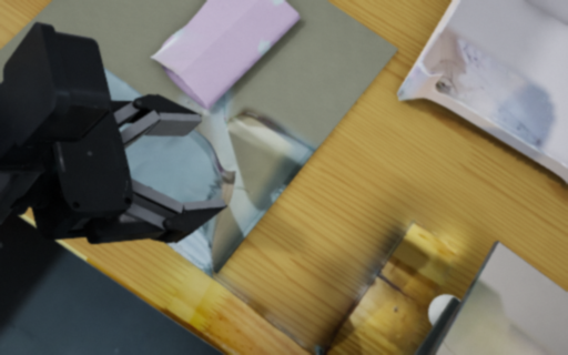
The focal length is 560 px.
Which is nearer in depth, pixel x=217, y=17 or pixel x=152, y=314?
A) pixel x=217, y=17
B) pixel x=152, y=314
Answer: A
camera to pixel x=262, y=250 longer than camera to pixel x=102, y=285?
A) No
B) Yes
Answer: A
Say the depth of pixel x=145, y=245.
A) 57.6 cm
B) 217.8 cm
C) 29.6 cm
D) 112.0 cm
Answer: A
How far is it from pixel x=102, y=285 over to pixel x=217, y=17?
A) 88.4 cm
B) 41.2 cm
Answer: A
Quick one: depth of pixel x=16, y=17?
A) 272.9 cm
B) 63.3 cm
C) 131.4 cm
D) 30.5 cm
Answer: B
distance camera pixel x=127, y=304
A) 213.4 cm
B) 131.8 cm
Answer: B
What distance separates pixel x=262, y=250 from pixel x=127, y=304?
A) 183.6 cm
B) 83.6 cm
Answer: B
